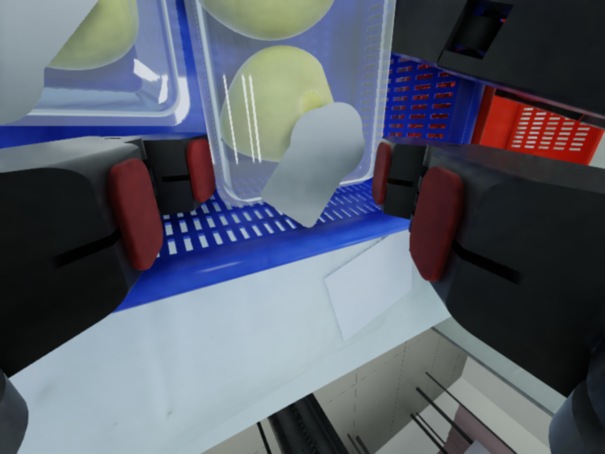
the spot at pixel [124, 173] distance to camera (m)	0.069
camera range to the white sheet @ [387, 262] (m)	0.380
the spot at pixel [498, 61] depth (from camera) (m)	0.132
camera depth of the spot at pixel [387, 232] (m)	0.175
